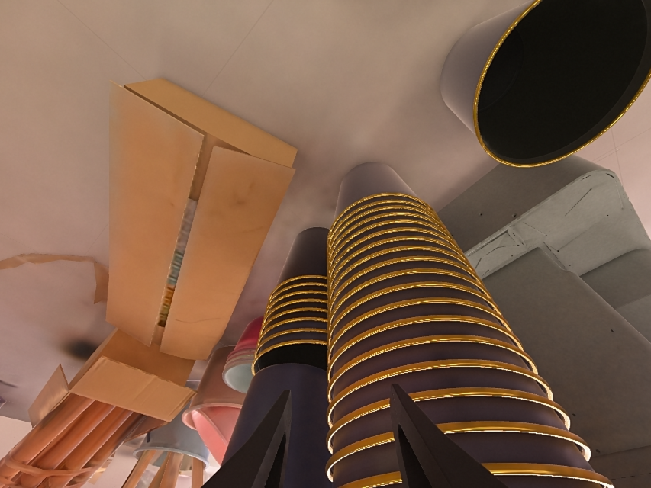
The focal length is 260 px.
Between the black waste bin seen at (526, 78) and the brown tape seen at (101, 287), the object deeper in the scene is the brown tape.
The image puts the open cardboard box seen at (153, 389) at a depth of 34.2 inches.
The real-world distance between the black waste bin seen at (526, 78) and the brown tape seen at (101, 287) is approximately 58.5 inches.
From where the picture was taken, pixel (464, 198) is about 26.6 inches away.
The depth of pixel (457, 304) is 11.2 inches.
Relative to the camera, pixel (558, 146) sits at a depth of 17.6 inches.
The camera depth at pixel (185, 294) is 30.5 inches.
